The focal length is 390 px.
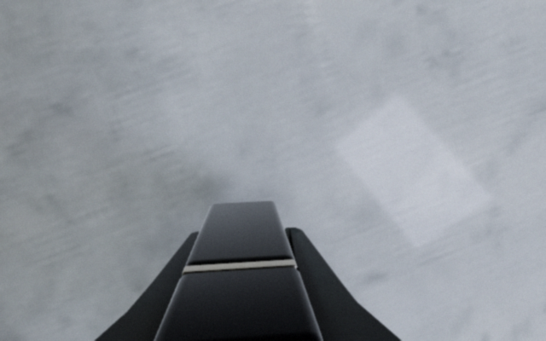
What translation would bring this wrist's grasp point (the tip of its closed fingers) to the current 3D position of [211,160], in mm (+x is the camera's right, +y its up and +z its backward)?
(-17, 24, -57)

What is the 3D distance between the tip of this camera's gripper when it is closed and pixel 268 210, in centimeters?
1.5

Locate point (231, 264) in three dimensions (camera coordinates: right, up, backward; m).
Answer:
(-0.007, -0.017, -0.068)

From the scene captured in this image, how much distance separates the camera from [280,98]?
0.153 metres

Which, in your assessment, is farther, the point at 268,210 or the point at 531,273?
the point at 531,273

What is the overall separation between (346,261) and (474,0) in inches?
4.65

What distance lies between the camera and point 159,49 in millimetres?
147

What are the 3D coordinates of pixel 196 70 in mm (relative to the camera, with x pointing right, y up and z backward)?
(-29, 39, -149)

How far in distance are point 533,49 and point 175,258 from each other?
0.165 meters

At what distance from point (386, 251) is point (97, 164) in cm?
12.4

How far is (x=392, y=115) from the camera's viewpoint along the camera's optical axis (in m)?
0.159

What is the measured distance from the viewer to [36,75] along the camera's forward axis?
144mm

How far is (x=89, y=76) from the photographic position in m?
0.146

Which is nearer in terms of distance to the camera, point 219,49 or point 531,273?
point 219,49

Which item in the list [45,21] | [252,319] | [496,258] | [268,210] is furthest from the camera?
[496,258]

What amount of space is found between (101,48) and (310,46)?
79mm

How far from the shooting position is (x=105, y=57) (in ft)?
0.477

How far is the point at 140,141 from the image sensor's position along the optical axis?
0.151m

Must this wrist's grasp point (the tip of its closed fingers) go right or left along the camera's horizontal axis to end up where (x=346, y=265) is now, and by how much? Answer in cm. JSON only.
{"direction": "right", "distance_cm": 3.9}

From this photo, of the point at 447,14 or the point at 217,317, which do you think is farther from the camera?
the point at 447,14

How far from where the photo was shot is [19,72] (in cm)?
14.4

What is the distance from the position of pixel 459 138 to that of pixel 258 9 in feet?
0.320

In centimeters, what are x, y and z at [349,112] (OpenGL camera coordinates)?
(3.1, 2.4, -15.7)

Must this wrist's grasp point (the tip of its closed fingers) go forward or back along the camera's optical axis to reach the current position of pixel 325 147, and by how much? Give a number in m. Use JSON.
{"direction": "forward", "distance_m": 0.061}

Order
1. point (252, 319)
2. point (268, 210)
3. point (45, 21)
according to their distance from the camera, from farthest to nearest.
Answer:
point (45, 21) → point (268, 210) → point (252, 319)

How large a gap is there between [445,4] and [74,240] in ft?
0.574

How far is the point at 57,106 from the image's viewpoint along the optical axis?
0.481 ft
